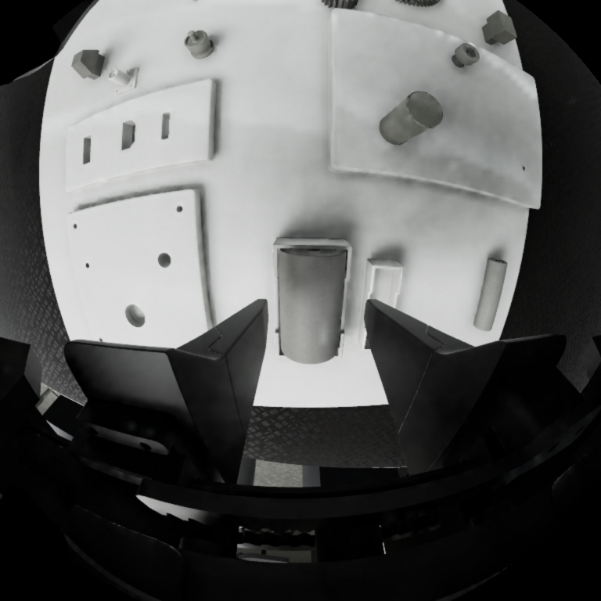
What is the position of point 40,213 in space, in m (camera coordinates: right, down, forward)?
(-0.226, -0.076, 0.129)

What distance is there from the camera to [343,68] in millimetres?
90

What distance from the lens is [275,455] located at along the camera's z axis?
227 millimetres

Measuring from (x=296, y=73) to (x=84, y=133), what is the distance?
0.14 metres

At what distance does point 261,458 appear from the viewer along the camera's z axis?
0.23 metres

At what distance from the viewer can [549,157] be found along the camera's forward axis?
0.367ft

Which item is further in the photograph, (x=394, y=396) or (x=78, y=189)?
(x=78, y=189)

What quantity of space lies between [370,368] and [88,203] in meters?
0.23

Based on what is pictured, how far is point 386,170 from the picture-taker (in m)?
0.11

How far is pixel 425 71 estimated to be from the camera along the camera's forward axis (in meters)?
0.09

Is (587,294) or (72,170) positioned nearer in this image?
(72,170)

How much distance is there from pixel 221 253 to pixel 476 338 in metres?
0.20

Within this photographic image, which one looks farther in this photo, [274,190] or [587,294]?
[587,294]

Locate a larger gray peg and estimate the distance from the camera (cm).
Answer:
(397,130), 8.8 cm

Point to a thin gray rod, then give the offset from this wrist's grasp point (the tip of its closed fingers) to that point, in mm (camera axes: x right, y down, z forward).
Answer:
(492, 300), offset (122, -4, 27)

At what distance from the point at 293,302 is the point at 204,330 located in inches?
2.67

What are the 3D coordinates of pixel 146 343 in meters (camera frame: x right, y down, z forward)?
(-0.110, 0.030, 0.157)

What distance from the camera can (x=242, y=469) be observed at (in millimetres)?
324

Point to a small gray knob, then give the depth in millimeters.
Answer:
(199, 50), 85 millimeters

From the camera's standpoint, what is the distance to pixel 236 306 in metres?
0.15

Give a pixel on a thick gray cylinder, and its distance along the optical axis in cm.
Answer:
(303,314), 12.1 cm
